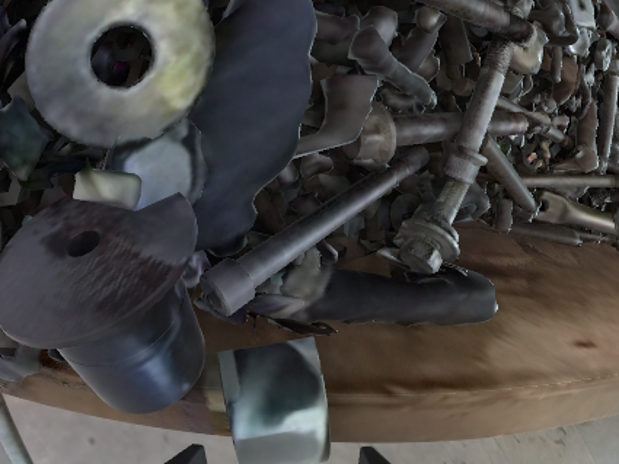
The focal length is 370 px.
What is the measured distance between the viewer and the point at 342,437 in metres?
0.10

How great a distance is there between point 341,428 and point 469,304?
58 millimetres

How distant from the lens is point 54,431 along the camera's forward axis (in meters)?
0.15

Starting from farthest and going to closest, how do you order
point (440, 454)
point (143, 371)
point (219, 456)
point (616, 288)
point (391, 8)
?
point (440, 454), point (219, 456), point (616, 288), point (391, 8), point (143, 371)

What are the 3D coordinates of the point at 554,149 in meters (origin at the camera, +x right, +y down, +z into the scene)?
(0.139, -0.050, 0.180)

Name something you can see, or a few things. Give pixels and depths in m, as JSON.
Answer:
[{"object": "wide metal washer", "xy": [178, 18], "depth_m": 0.061}, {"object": "dark flanged cylinder", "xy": [109, 255], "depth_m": 0.063}, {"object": "long socket head bolt", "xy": [300, 236], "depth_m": 0.094}, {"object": "flanged bolt", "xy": [495, 67], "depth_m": 0.101}, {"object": "hex bolt", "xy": [418, 234], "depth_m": 0.119}]

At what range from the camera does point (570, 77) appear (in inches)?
5.05

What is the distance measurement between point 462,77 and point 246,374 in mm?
119

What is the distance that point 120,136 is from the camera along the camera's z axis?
0.219ft

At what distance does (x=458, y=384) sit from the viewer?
9.7cm

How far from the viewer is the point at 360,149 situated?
0.10 meters

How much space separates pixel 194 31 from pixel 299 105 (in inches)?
1.03

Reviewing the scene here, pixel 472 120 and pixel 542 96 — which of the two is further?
pixel 542 96

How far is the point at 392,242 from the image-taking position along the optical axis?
0.14 metres

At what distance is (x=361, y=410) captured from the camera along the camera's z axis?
96mm

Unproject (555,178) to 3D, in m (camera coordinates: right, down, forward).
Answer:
(0.145, -0.035, 0.187)

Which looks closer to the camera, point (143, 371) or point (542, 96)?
point (143, 371)

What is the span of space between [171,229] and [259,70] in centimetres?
3.6
